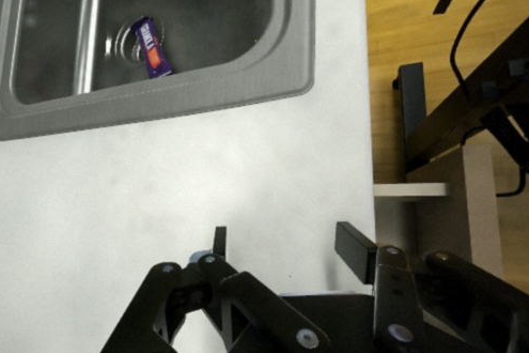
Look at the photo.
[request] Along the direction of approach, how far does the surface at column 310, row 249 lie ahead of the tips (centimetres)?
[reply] Around 2.4 centimetres
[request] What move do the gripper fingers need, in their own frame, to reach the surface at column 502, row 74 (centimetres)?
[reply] Right 22.4 centimetres, up 11.7 centimetres, forward 8.9 centimetres
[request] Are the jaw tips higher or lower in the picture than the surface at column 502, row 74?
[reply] Lower
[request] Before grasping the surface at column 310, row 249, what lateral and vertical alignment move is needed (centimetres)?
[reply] Right 3.2 centimetres, down 2.7 centimetres
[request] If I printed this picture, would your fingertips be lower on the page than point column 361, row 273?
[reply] No
